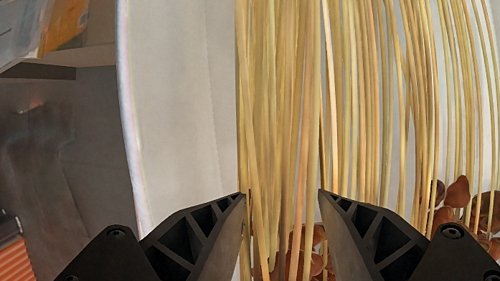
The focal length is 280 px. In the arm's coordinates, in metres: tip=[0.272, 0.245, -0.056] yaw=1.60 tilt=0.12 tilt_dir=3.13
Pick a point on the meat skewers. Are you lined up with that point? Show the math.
Meat skewers: at (425, 127)
Going straight down, the gripper lands at: (284, 168)
Gap right in the image ≈ 0.080 m
Gap up in the image ≈ 0.024 m
Image right, in the arm's axes = (cos(yaw), sin(yaw)) = (cos(1.60), sin(1.60)) = (-0.029, 1.000)
Image up, in the arm's axes = (-sin(yaw), cos(yaw)) = (-1.000, -0.029)
Move = gap right * image right + gap up * image up = 0.080 * (-0.029, 1.000) + 0.024 * (-1.000, -0.029) = (-0.026, 0.079) m
New position = tip + move = (0.272, 0.245) + (-0.026, 0.079) = (0.246, 0.324) m
Distance to move = sqrt((-0.026)^2 + 0.079^2) = 0.083 m
Lined up (within 0.02 m)? 0.083 >= 0.02, so no
